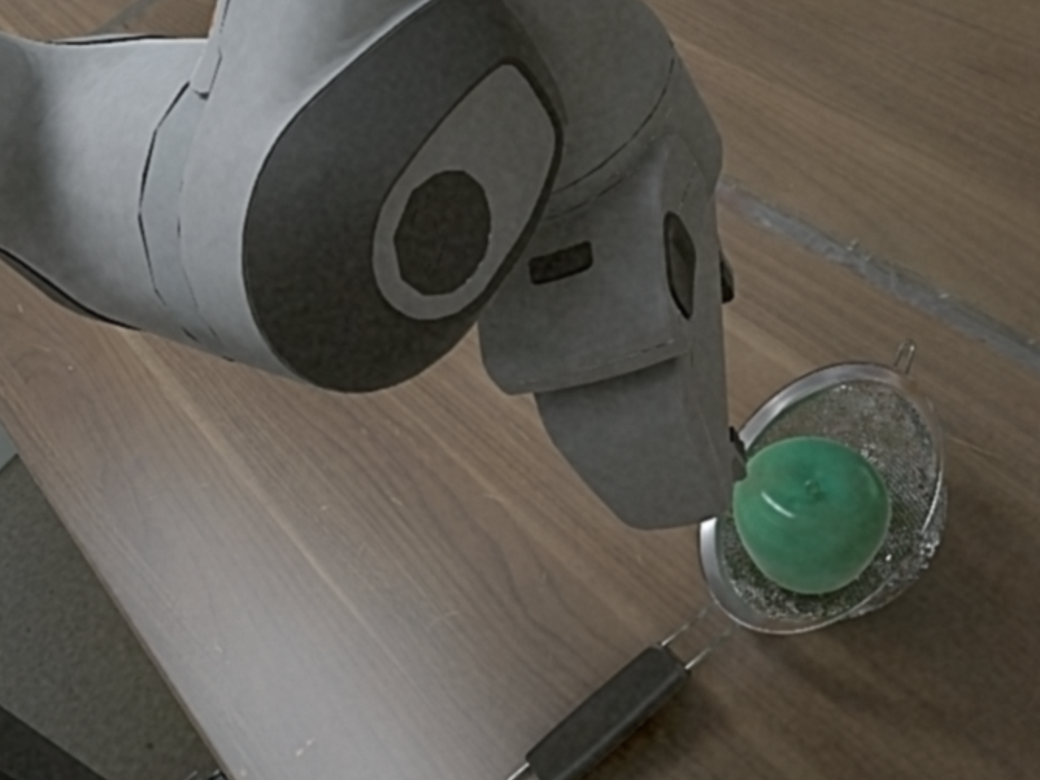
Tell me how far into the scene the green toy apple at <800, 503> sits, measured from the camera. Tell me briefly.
Estimated at 0.543 m.

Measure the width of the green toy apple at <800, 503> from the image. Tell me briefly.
0.069 m or so.

